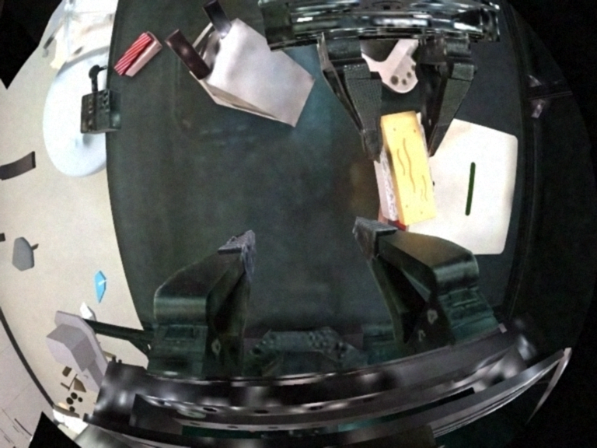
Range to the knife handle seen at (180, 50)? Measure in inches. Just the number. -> 7
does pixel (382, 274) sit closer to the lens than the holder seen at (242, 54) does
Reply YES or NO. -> YES
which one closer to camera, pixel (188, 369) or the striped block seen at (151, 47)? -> pixel (188, 369)
